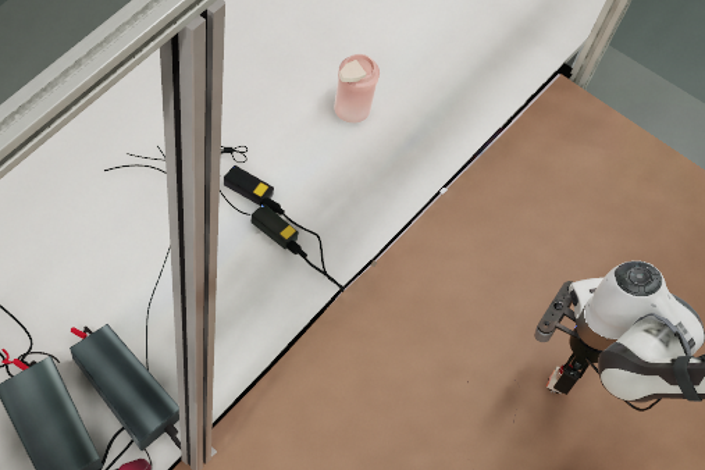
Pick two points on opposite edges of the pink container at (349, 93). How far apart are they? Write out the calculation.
Real size ≈ 14.4 cm
Edges: (353, 122), (360, 54)
Size in pixels = sqrt((360 - 353)^2 + (122 - 54)^2) = 68 px
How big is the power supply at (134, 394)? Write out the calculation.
Real size ≈ 23.6 cm
Edges: (89, 335), (163, 433)
Size in pixels = sqrt((163 - 89)^2 + (433 - 335)^2) = 123 px
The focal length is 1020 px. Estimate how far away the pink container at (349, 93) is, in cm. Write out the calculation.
Depth = focal length * real size / size in pixels = 1020 * 14.4 / 68 = 216.0 cm
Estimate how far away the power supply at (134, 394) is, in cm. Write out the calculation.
Depth = focal length * real size / size in pixels = 1020 * 23.6 / 123 = 195.7 cm
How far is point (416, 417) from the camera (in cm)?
194.5
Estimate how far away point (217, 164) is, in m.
1.019
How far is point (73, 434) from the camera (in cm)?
186.2
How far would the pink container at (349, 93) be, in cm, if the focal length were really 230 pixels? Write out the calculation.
Depth = focal length * real size / size in pixels = 230 * 14.4 / 68 = 48.7 cm
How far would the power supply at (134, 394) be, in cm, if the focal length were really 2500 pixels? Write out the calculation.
Depth = focal length * real size / size in pixels = 2500 * 23.6 / 123 = 479.7 cm
